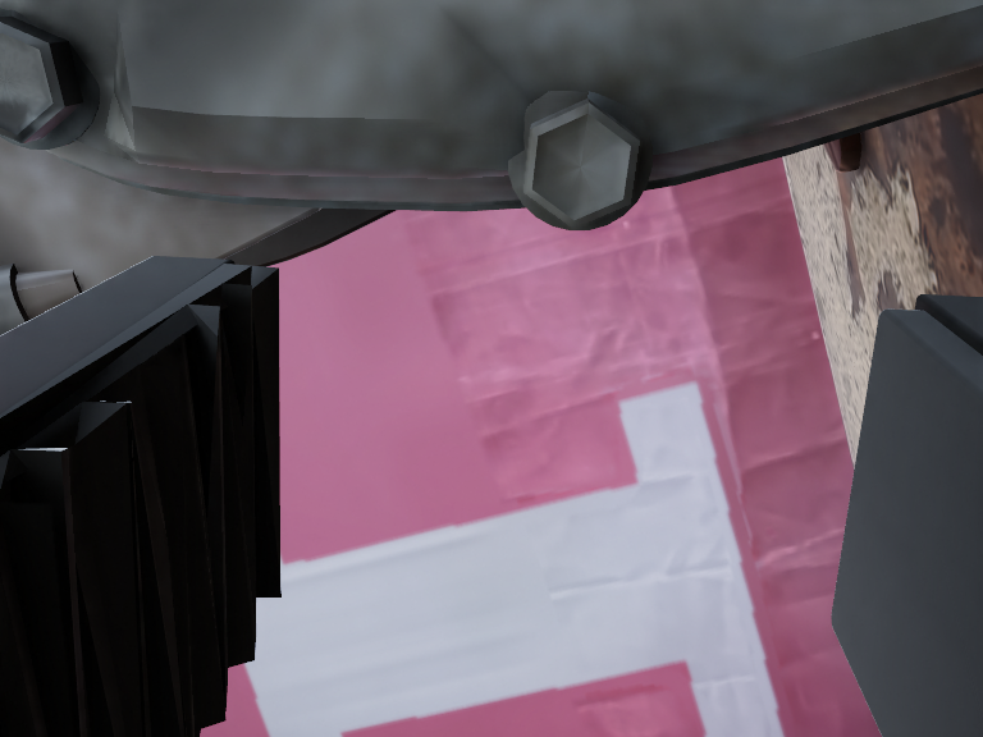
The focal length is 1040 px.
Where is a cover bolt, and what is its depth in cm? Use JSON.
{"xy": [590, 155], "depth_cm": 10.6}
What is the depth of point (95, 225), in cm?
14.7
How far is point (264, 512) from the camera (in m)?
0.082
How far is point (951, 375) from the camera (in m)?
0.063
